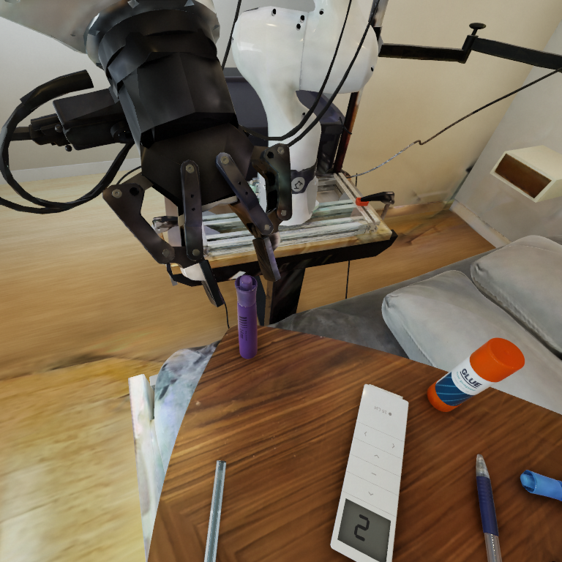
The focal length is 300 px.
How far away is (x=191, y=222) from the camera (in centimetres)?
20.5

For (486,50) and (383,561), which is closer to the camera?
(383,561)

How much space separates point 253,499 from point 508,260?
0.838 metres

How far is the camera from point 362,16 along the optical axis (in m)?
0.477

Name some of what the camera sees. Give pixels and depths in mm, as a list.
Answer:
- white remote (381,450): 254 mm
- glue stick (453,395): 269 mm

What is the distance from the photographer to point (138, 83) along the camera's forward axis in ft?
0.578

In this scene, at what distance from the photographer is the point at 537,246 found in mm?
821

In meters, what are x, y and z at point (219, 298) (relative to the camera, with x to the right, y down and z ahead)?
(-0.047, 0.014, 0.226)

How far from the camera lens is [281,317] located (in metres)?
1.034

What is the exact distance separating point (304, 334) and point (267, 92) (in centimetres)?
45.1

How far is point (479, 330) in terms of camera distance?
689 millimetres

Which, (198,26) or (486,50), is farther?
(486,50)

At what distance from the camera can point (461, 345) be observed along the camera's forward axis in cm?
68.3

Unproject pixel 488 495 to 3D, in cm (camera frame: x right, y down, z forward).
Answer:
(17.1, 17.6, 24.3)

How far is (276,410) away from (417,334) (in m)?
0.580

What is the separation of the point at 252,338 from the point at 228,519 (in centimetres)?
14.3

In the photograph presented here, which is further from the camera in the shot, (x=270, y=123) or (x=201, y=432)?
(x=270, y=123)

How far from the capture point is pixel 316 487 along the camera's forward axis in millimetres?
248
